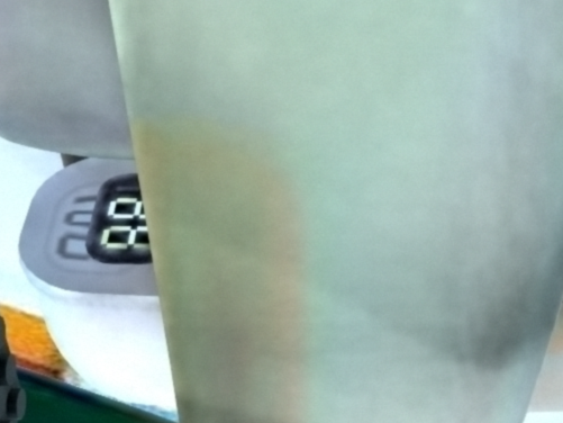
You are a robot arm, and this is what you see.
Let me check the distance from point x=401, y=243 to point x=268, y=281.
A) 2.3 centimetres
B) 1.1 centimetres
B
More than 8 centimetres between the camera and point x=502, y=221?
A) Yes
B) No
B
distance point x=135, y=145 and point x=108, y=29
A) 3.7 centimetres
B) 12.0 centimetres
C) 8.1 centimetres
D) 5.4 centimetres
A
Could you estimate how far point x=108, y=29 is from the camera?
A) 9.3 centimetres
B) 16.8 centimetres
A
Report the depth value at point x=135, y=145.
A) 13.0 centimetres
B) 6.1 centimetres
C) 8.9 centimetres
B
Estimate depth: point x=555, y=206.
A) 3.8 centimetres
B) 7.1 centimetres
B
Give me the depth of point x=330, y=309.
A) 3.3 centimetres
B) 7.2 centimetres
B
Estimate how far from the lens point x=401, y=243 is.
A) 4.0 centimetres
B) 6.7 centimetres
B
